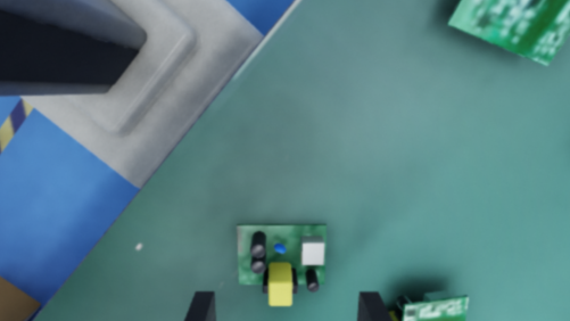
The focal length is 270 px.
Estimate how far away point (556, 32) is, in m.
0.111
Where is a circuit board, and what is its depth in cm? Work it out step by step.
Location: (295, 264)
Edge pixels: (237, 265), (325, 265)
Size in pixels = 325 − 237 = 88 px
Real size ≈ 4.8 cm
Depth = focal length × real size / size in pixels = 270 × 4.8 / 88 = 14.7 cm
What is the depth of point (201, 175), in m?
0.141
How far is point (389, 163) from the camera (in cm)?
13.9
